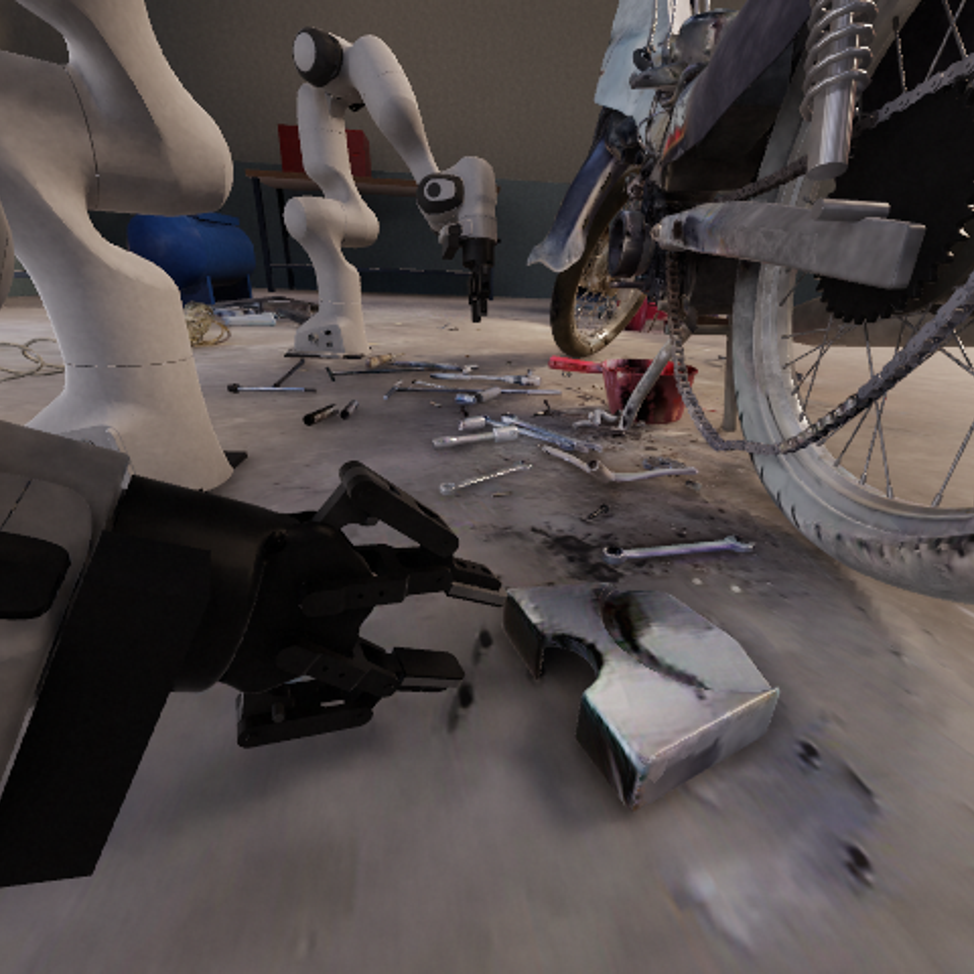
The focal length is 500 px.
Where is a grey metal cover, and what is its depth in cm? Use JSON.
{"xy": [668, 666], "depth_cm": 30.5}
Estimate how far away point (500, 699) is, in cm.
31.5
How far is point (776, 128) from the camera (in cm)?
53.2
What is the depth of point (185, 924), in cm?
20.3
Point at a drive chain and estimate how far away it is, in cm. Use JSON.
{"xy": [928, 337], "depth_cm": 31.5}
